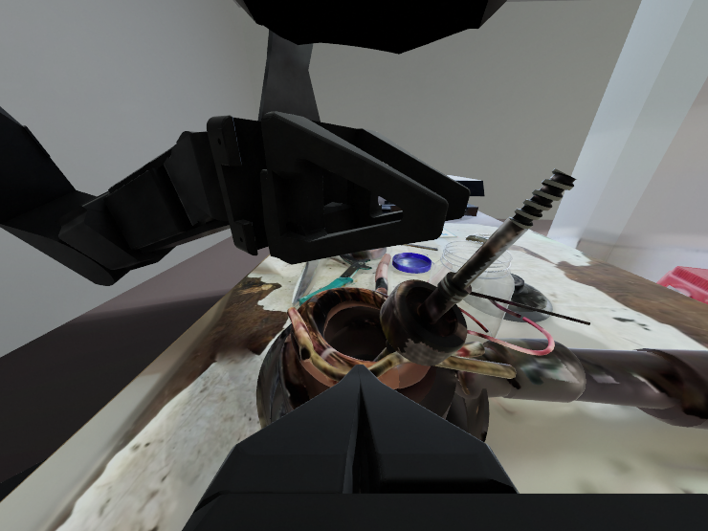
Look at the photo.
depth reading for the blue plastic jar lid at column 407, row 260 (centimeters)	43.6
greater camera distance (the pink handled pliers at column 384, row 263, the rotor shaft at column 409, row 330)	pink handled pliers
the point at column 252, row 128 distance to camera (centimeters)	10.8
depth of the point at column 179, row 206 (centimeters)	22.3
camera-to-point at column 25, row 220 distance (centimeters)	27.8
